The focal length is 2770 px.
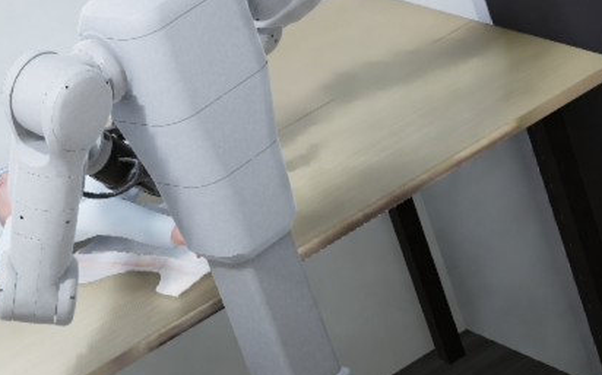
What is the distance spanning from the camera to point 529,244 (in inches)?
197.97

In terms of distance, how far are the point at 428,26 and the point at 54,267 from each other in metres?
1.20

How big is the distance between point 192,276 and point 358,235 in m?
1.08

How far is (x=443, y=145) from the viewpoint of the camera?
4.36 meters

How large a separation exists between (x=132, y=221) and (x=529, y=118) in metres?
0.65

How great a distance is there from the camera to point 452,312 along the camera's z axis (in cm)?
540.9

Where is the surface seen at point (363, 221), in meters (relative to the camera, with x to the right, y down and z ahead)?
(0.095, 0.052, 4.246)

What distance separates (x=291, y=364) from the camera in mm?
4035

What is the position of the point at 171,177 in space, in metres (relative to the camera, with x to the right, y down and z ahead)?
(-0.182, -0.014, 3.904)

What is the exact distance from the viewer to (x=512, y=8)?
15.266ft

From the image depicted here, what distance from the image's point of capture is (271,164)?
12.923ft

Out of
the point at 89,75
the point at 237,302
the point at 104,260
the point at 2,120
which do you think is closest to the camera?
the point at 89,75

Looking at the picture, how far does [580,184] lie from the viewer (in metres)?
4.61

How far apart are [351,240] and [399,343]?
0.25 m

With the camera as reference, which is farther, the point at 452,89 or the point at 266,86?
the point at 452,89

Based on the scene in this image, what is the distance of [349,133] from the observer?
451.6 centimetres

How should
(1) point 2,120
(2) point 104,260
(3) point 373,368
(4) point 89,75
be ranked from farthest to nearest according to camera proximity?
1. (3) point 373,368
2. (1) point 2,120
3. (2) point 104,260
4. (4) point 89,75

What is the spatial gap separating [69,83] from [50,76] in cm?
3.4

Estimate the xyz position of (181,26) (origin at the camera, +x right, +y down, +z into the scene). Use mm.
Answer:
(-163, -220, 3791)

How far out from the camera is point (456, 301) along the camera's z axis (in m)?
5.41

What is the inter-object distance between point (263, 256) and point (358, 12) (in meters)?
1.10

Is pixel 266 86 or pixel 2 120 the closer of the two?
pixel 266 86

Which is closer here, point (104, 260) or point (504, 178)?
point (104, 260)
